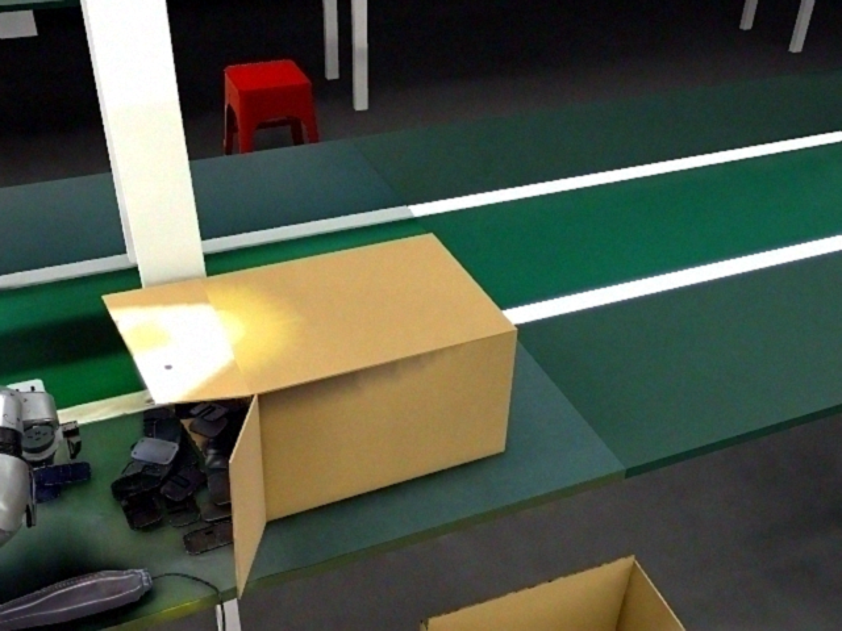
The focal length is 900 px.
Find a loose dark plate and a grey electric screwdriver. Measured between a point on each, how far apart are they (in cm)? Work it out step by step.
Loose dark plate: pixel (219, 530), depth ≈ 124.8 cm
Grey electric screwdriver: pixel (15, 615), depth ≈ 108.7 cm
Gap across the image ≈ 21.9 cm
Depth gap = 124.8 - 108.7 = 16.1 cm
Straight-line distance = sqrt(gap across the image^2 + depth gap^2) = sqrt(21.9^2 + 16.1^2) = 27.2 cm
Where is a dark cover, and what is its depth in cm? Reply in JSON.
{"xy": [144, 506], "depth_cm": 126.8}
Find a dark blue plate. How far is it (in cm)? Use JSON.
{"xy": [76, 475], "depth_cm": 132.3}
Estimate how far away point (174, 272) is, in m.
1.347
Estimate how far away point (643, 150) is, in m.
2.324
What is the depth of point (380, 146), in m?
2.300
